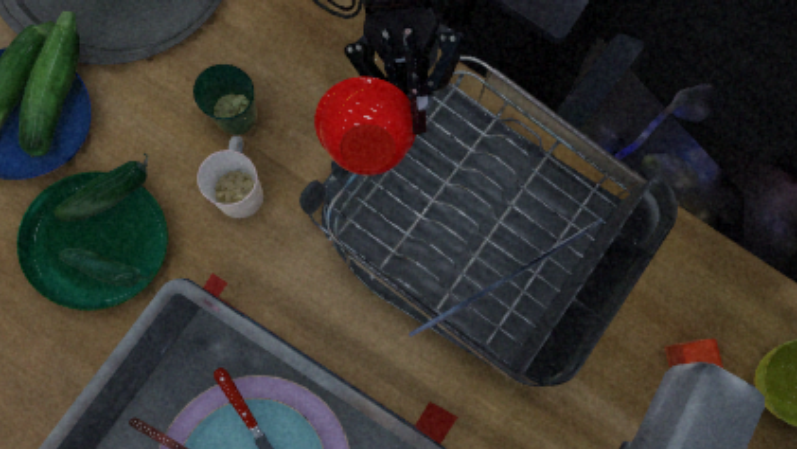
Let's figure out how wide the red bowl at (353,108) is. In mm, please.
102 millimetres

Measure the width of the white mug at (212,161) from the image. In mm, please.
73 millimetres

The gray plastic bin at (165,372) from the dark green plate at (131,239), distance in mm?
184 millimetres

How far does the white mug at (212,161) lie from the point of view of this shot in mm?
797 millimetres

